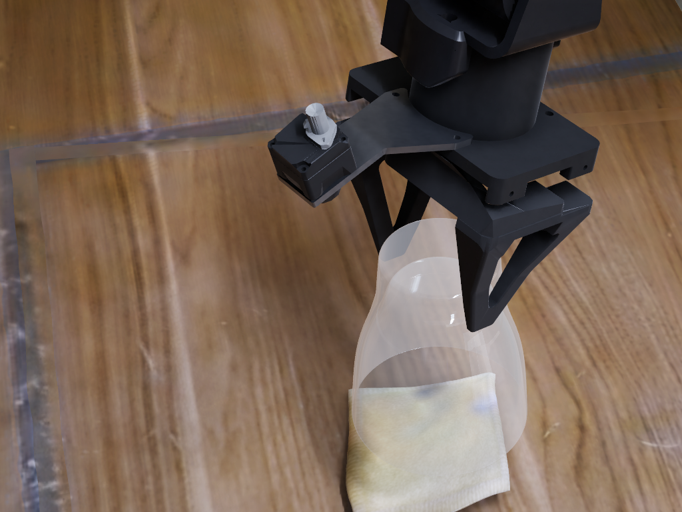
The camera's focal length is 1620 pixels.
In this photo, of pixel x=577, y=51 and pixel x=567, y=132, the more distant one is pixel x=577, y=51.
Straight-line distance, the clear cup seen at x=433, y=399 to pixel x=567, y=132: 6 in.
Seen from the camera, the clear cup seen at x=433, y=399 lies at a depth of 30 in.
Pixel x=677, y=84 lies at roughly 43 in from the camera.
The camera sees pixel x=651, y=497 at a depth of 34 in.
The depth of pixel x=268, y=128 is 43 in.
